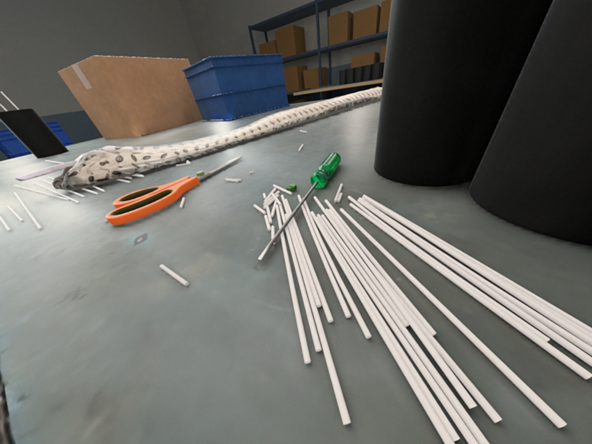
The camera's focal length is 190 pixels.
- How far off is the white tube @ <526, 330> from whoever took this picture? [inches]
- 2.8 in.
- Which one's further back, the surface at <522, 111> or the surface at <576, 31>?
- The surface at <522, 111>.
- I'd like the distance from the camera to the blue crate @ <241, 80>. [inches]
- 32.4 in.
- please estimate depth for the black cylinder @ <31, 122>
[inches]
- 27.0 in.
- Distance of the large carton @ <96, 85> from camera < 22 in? Answer yes or no.
- No.
- Find the depth of the surface at <579, 381>. [inches]
- 2.4 in.
- The blue crate @ <241, 80> and the surface at <157, 95>: distance? [inches]
- 16.7 in.
- How far apart are the white tube @ <526, 330> and the black cylinder @ <31, 122> in real space, point to point? [inches]
- 51.0 in.
